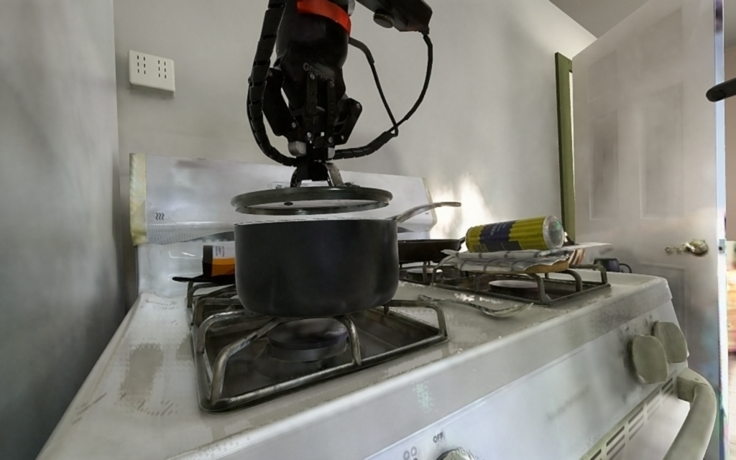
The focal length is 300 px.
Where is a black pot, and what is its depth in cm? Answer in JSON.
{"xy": [358, 256], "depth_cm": 25.4}
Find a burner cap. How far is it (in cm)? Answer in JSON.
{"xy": [290, 339], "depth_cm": 29.7}
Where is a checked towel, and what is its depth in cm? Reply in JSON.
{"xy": [470, 263], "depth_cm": 49.0}
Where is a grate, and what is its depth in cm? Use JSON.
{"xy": [215, 399], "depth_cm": 19.4}
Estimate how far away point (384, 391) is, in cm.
19.1
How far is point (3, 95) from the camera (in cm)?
19.4
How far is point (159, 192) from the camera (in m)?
0.57
